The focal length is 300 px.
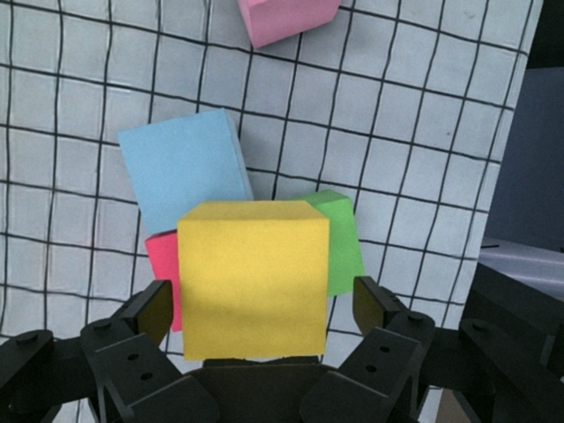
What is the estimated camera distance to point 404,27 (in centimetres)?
25.3

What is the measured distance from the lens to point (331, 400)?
5.6cm

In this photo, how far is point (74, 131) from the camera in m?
0.26

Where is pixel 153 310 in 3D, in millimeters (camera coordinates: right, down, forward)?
(-50, 39, 117)

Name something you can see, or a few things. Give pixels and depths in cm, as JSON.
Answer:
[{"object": "yellow cube", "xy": [233, 297], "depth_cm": 14.4}, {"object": "light blue cube", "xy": [164, 151], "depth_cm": 19.7}]

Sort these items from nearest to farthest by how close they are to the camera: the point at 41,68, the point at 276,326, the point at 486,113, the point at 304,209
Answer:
the point at 276,326 → the point at 304,209 → the point at 41,68 → the point at 486,113

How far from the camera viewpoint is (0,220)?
0.878 ft

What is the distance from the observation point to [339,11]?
0.25 metres

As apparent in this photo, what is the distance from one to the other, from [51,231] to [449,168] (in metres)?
0.36

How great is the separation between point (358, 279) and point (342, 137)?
166 mm

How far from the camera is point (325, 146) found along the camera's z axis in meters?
0.27

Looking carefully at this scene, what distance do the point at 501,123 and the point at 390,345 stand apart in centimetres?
28.7

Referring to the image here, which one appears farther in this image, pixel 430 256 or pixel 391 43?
pixel 430 256

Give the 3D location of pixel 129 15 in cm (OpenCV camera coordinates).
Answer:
(-12.2, -15.7, 24.2)

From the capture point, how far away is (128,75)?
0.25 m

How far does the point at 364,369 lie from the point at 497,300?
0.43 meters

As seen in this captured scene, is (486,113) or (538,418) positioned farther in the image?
(486,113)

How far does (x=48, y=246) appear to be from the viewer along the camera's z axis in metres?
0.27
